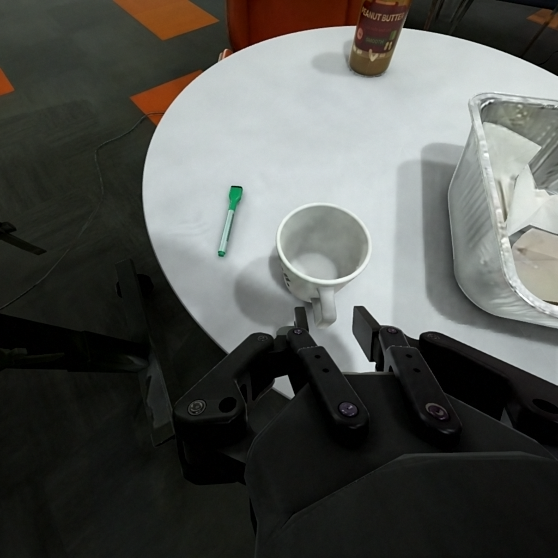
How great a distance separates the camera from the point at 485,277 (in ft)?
0.798

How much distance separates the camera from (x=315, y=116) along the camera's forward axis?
447 millimetres

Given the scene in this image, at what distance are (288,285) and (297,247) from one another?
0.174ft

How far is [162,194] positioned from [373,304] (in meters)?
0.355

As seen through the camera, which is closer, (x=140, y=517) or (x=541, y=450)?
(x=541, y=450)

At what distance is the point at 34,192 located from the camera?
132.4cm

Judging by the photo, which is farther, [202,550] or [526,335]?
[202,550]

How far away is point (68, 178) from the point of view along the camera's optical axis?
137.1 cm

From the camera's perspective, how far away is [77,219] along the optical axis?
1.251m

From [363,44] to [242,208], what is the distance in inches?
17.17

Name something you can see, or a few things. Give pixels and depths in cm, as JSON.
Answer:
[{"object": "peanut butter jar", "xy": [367, 59], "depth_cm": 47.4}, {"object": "green marker", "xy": [225, 241], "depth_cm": 32.1}, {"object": "white cup", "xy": [329, 259], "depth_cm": 31.1}]

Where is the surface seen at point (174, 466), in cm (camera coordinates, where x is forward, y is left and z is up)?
(82.3, 37.4, -67.0)

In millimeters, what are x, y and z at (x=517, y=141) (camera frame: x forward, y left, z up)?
(317, -328, 189)

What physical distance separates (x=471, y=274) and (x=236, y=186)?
334mm

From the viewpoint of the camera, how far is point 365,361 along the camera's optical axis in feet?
0.877

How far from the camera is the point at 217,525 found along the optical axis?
0.762m

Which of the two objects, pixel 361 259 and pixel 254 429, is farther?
pixel 254 429

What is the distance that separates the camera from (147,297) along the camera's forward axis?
1.077 meters
